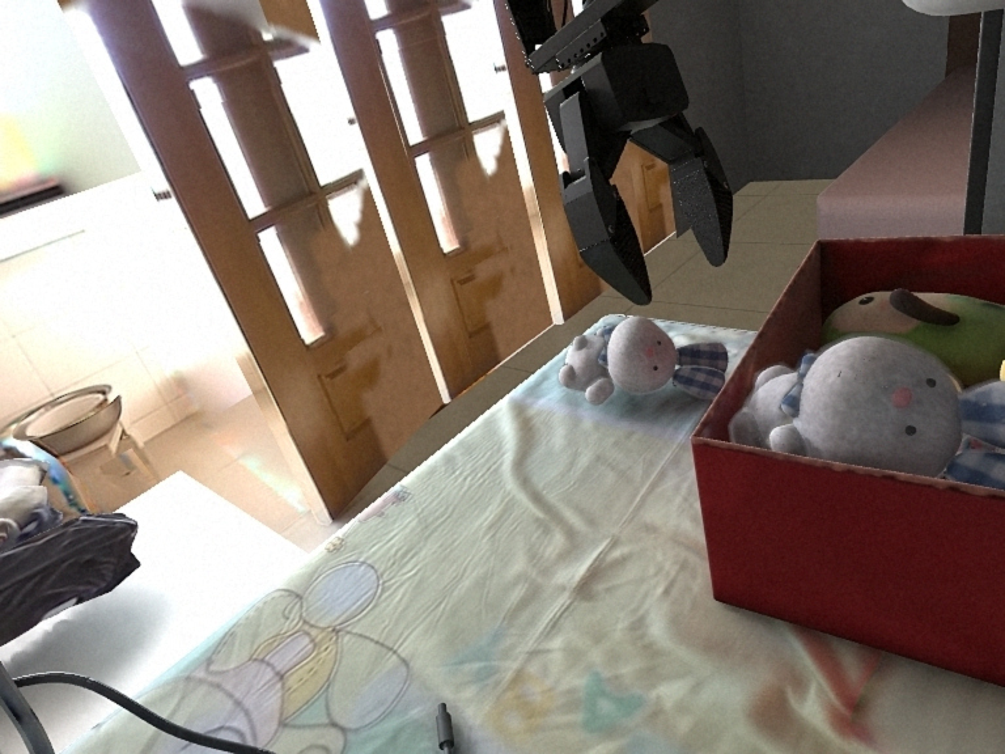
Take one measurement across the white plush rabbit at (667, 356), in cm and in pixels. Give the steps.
Physical span ≈ 15.6 cm
Edge pixels: (562, 364), (728, 352)
Span in the image = √((728 − 562)² + (364 − 352)²) = 166 px
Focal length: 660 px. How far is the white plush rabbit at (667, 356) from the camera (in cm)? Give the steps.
Depth = focal length × physical span / span in the image = 660 × 15.6 / 166 = 62.0 cm
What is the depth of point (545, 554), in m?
0.495
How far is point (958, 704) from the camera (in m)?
0.334
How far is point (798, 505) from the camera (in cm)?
34.5
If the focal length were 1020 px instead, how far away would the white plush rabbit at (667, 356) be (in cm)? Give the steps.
Depth = focal length × physical span / span in the image = 1020 × 15.6 / 166 = 95.9 cm
